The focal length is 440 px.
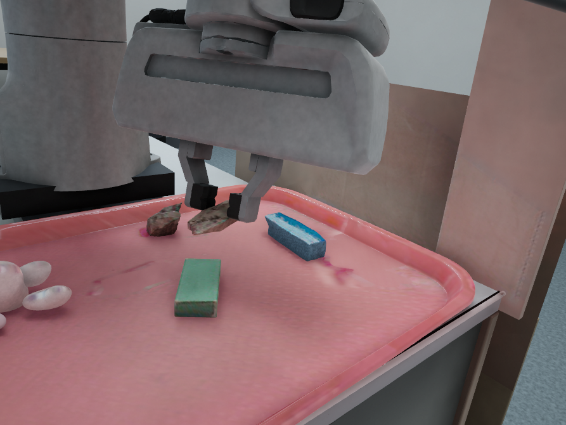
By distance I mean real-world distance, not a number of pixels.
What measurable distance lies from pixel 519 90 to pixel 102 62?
0.370 meters

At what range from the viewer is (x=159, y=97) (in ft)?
1.002

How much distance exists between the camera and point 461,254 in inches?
16.11

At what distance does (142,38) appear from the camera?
31.0 cm

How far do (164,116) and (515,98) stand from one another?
10.76 inches

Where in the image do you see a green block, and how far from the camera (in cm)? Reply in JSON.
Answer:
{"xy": [189, 295], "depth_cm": 30.6}

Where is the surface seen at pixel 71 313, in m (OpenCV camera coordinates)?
(-0.142, 0.068, 0.297)

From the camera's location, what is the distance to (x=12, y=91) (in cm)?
40.9

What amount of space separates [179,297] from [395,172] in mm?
276

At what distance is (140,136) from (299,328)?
0.301m

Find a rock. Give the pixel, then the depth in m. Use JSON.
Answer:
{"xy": [168, 217], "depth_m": 0.412}

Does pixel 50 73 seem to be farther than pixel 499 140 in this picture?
Yes

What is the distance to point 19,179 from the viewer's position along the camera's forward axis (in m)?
0.427

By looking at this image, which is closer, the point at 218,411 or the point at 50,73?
the point at 218,411

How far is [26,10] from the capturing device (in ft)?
1.250

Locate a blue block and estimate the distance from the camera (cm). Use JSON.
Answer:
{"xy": [283, 224], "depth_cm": 42.2}

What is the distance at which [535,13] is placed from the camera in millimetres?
328

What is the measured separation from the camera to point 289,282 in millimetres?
359

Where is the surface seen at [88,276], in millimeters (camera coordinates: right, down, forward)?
(-151, 50, 342)

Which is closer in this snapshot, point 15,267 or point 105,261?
point 15,267
